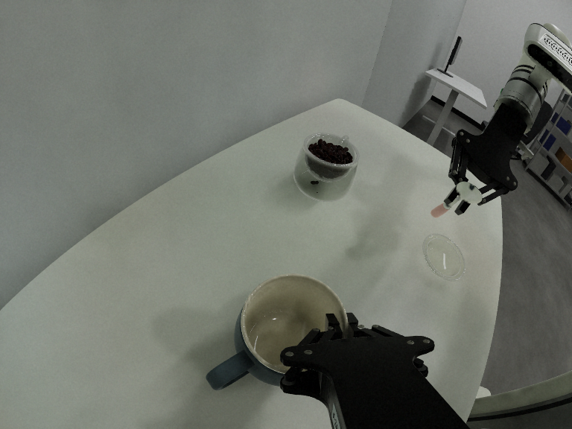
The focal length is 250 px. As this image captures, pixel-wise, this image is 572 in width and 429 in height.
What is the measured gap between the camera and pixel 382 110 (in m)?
1.344

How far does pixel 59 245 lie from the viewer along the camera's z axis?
0.907ft

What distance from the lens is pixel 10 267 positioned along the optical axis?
0.651ft

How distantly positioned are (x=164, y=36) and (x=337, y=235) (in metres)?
0.385

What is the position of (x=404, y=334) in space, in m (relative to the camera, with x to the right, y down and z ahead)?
(0.156, 0.157, 0.275)

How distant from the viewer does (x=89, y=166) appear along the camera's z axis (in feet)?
0.889

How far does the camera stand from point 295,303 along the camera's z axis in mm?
240

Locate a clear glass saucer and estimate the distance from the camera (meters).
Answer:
(445, 260), 0.359 meters

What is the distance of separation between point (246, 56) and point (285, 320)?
430 mm

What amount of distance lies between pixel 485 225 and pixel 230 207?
54.9cm

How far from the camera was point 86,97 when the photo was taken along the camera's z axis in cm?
21.5

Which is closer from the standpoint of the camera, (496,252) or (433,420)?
(433,420)

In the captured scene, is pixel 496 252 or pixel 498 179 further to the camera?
pixel 496 252

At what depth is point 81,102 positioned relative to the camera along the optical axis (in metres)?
0.212

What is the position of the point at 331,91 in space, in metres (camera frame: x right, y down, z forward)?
(0.147, -0.392, 0.721)

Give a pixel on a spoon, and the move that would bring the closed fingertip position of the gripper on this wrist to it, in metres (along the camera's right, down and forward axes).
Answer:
[468, 191], offset (0.117, -0.107, -0.009)

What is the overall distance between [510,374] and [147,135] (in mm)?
1903

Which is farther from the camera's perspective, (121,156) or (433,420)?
(121,156)

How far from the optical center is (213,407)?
19.7 cm
